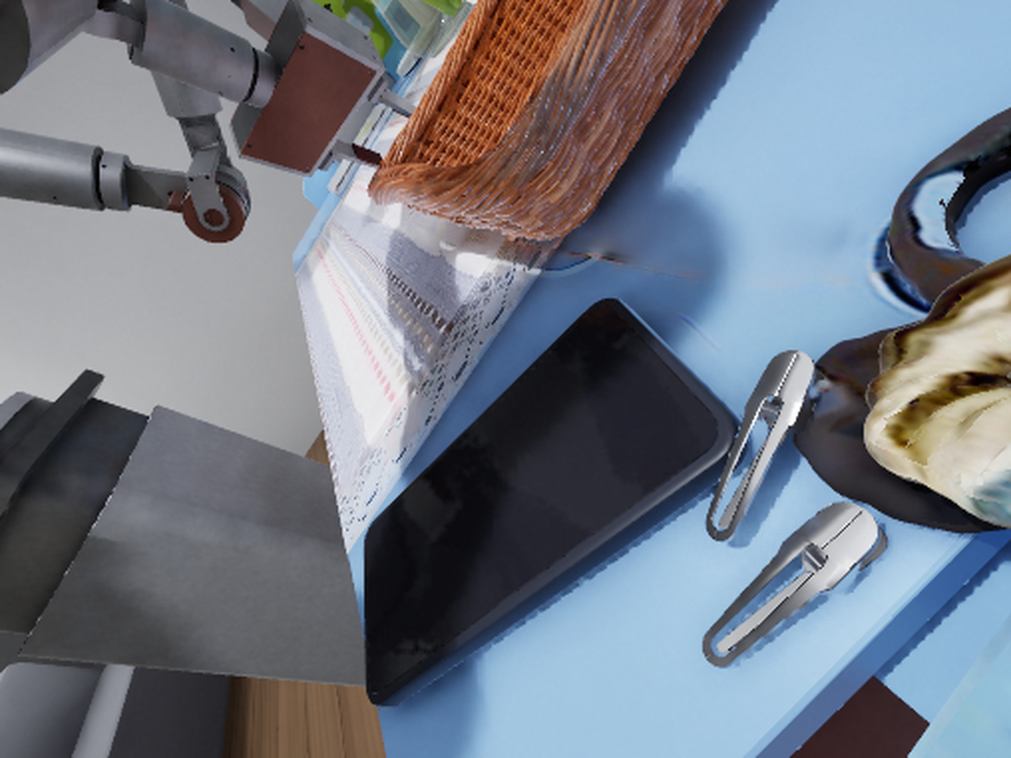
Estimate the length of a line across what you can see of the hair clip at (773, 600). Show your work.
Physical span ≈ 4.5 cm
Opposite edges: (706, 658), (871, 516)
Apparent span = √((871 − 706)² + (658 − 516)²) = 218 px
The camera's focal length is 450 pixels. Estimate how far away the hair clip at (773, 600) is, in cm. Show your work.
Distance = focal length × physical span ÷ apparent span = 450 × 4.5 ÷ 218 = 9.3 cm
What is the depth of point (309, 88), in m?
0.415
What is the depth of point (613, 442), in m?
0.131
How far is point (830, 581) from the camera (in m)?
0.085
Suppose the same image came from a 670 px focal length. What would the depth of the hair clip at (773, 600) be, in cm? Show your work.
Distance = focal length × physical span ÷ apparent span = 670 × 4.5 ÷ 218 = 13.8 cm
